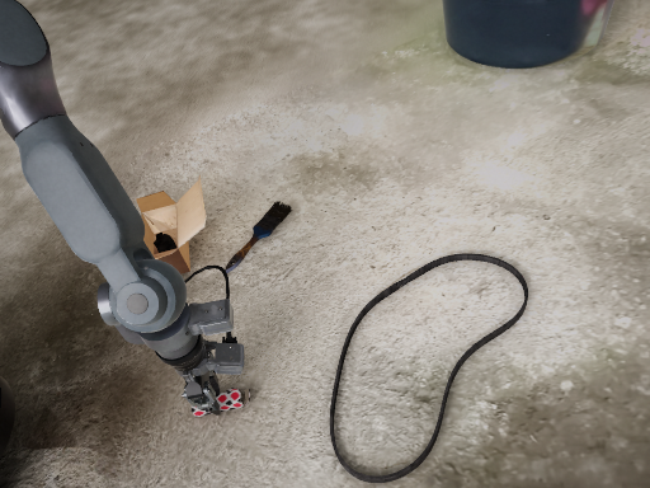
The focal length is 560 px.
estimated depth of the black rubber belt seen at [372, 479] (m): 0.81
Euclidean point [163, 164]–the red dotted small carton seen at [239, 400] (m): 0.76
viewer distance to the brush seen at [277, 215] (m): 1.23
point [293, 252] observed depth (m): 1.16
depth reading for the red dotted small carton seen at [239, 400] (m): 0.92
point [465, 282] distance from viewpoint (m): 1.04
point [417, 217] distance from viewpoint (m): 1.17
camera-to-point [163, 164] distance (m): 1.45
